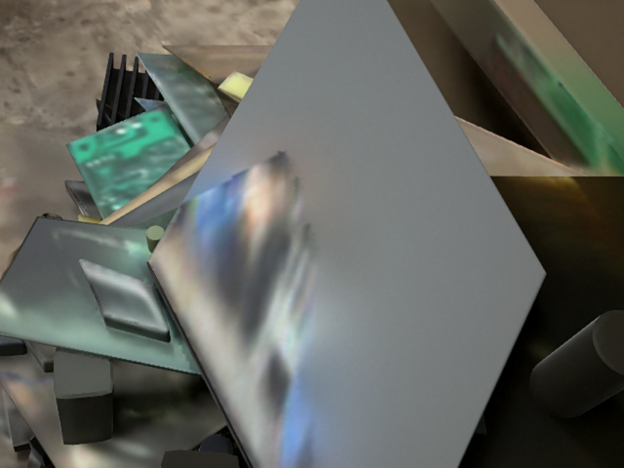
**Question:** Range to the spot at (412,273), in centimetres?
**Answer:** About 25.6 cm

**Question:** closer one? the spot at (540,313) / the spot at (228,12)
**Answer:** The spot at (540,313)

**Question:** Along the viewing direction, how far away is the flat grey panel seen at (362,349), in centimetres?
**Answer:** About 24.0 cm

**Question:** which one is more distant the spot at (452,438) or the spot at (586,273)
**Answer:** The spot at (586,273)

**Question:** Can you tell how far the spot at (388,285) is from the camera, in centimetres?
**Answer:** About 25.3 cm

